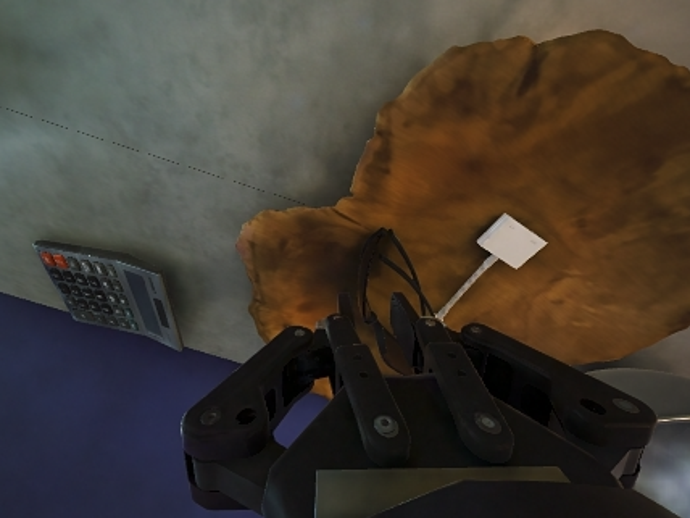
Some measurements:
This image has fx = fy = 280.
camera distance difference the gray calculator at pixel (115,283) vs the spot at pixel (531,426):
0.178 m
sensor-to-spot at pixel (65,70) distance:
0.181 m
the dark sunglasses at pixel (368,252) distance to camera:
0.188 m
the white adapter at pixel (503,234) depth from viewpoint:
0.194 m
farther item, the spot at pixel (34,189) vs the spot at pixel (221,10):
the spot at pixel (34,189)
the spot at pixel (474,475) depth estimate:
0.062 m
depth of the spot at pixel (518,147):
0.154 m
